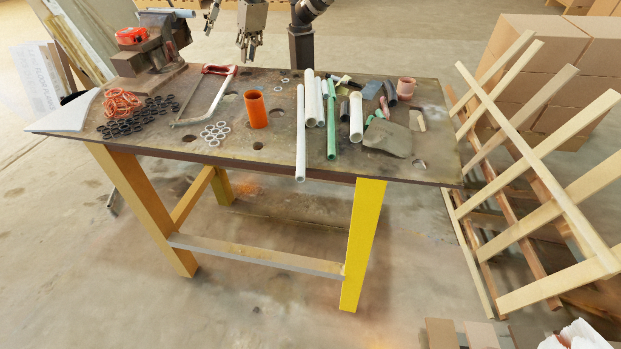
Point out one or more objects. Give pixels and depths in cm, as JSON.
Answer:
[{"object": "grey sandpaper sheet", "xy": [394, 134], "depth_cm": 67.4}, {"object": "red handled hacksaw", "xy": [194, 120], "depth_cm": 75.2}, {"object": "wide white pipe", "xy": [355, 96], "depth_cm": 77.7}, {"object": "orange pipe", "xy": [256, 117], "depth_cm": 70.8}, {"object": "orange-brown pipe", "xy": [402, 91], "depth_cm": 79.7}]

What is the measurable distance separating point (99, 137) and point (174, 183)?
1026 mm

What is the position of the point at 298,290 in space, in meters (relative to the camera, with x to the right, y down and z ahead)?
(-0.056, 0.523, 1.207)

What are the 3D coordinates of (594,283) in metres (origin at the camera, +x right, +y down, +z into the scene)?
(1.245, 0.481, 1.176)

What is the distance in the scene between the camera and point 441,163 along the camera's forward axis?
61.8 cm

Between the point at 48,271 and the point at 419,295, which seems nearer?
the point at 419,295

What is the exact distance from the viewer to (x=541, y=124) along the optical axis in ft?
5.510

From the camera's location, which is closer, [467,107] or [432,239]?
[432,239]

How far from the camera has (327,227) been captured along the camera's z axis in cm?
143.1

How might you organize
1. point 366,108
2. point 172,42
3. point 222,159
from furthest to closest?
point 172,42 > point 366,108 > point 222,159

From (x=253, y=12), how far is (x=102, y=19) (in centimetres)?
164.0

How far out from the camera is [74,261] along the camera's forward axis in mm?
1352

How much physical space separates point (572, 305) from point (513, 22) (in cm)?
146.4

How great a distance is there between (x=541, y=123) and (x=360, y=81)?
58.54 inches

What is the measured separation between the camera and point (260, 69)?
1003 millimetres

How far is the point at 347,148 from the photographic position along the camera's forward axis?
2.184 ft

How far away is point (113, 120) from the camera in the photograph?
2.555 ft

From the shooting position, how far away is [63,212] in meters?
1.573
